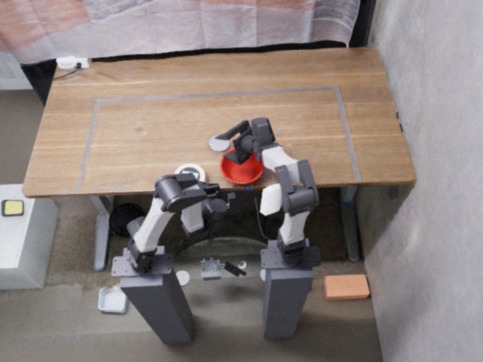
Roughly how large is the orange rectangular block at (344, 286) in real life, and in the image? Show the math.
Physical size ≈ 22.3 cm
Opposite edges: (324, 287), (368, 286)
Apparent size = √((368 - 324)² + (287 - 286)²) = 44 px
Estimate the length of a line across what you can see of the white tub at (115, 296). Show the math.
Physical size ≈ 14.4 cm
Opposite edges: (98, 298), (127, 299)
Apparent size = √((127 - 98)² + (299 - 298)²) = 29 px
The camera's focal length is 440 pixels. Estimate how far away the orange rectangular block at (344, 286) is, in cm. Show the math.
Distance = focal length × physical size / apparent size = 440 × 22.3 / 44 = 223.0 cm
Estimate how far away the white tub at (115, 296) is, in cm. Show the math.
Distance = focal length × physical size / apparent size = 440 × 14.4 / 29 = 218.5 cm
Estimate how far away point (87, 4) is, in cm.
172.3
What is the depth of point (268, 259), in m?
1.466
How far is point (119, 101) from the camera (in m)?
1.869
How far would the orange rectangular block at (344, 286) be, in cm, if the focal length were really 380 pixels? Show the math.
Distance = focal length × physical size / apparent size = 380 × 22.3 / 44 = 192.6 cm
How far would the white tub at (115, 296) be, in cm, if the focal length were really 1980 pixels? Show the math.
Distance = focal length × physical size / apparent size = 1980 × 14.4 / 29 = 983.2 cm
